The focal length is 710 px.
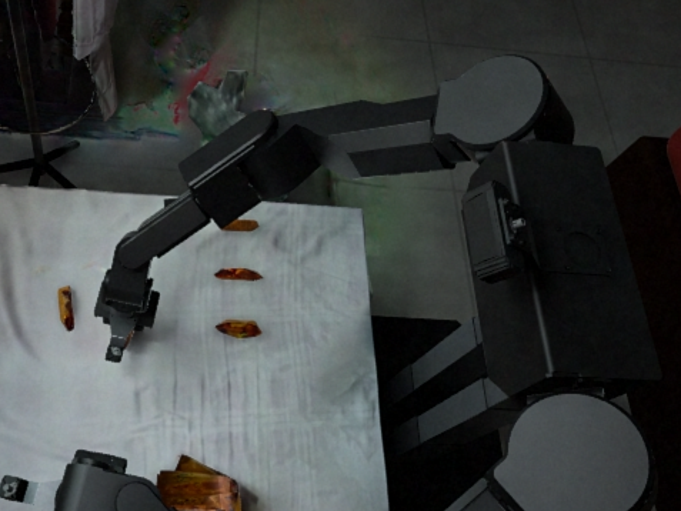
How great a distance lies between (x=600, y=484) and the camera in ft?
2.173

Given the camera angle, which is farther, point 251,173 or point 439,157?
point 251,173

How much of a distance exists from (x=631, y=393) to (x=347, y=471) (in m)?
1.136

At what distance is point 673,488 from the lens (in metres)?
1.955

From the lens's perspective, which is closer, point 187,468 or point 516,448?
point 516,448

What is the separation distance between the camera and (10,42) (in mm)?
1357

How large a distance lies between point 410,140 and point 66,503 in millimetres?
585

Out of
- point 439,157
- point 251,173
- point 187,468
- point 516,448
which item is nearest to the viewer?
point 516,448

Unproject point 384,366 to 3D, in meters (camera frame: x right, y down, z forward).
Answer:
(0.094, 0.258, 1.703)

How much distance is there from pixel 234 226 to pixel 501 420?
0.612 meters

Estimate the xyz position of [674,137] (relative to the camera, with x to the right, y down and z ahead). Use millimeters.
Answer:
(861, -311, 2056)

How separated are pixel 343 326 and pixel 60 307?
0.538 m

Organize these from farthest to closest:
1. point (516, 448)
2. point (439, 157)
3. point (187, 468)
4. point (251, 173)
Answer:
point (187, 468) > point (251, 173) > point (439, 157) > point (516, 448)

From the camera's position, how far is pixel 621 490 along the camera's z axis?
65.5 centimetres

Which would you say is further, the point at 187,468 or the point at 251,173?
the point at 187,468

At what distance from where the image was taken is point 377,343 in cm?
172.3

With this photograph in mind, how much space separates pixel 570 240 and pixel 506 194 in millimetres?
96

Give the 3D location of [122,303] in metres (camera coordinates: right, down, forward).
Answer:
(-0.354, 0.078, 1.112)

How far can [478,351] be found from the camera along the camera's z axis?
1129mm

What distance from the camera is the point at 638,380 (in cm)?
71.8

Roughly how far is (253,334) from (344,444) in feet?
0.841

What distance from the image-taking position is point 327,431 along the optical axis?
1301 mm

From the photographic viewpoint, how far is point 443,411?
3.922 feet
